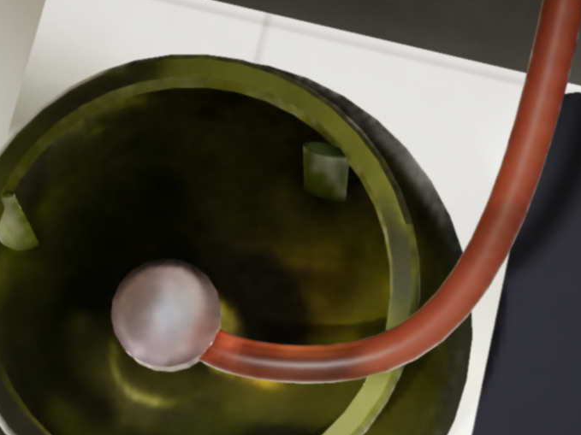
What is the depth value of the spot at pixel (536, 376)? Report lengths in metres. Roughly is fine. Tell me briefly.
0.82 metres.

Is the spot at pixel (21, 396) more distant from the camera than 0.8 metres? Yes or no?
no

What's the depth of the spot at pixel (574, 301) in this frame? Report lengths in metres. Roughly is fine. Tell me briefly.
It's about 0.83 metres away.

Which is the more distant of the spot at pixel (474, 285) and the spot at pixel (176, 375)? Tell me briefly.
It's the spot at pixel (176, 375).

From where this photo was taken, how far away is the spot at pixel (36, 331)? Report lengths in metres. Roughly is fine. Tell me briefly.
Around 0.60 metres.

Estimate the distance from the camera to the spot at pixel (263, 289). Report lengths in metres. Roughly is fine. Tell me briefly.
It's about 0.59 metres away.

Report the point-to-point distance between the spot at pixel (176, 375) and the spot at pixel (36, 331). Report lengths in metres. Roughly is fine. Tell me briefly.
Straight line: 0.06 metres.

